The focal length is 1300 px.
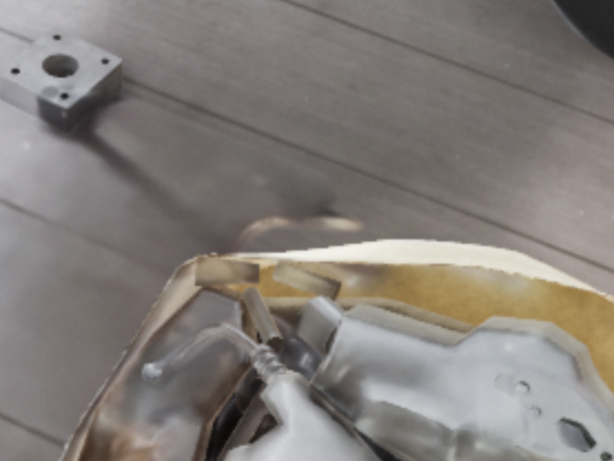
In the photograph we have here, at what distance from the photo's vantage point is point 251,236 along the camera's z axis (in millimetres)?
929

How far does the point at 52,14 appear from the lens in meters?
1.071

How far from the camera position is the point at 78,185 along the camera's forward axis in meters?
0.942

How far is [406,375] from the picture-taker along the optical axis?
65.4 centimetres

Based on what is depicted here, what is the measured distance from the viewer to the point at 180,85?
1031mm

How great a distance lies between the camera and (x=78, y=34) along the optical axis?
3.470 feet

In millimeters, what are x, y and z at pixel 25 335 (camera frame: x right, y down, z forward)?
(-183, 69, 841)

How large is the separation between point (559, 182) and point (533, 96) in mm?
100

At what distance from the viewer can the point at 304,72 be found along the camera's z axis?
1.061m

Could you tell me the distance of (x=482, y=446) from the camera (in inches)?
25.20

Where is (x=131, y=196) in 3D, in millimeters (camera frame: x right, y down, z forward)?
(-126, -24, 941)
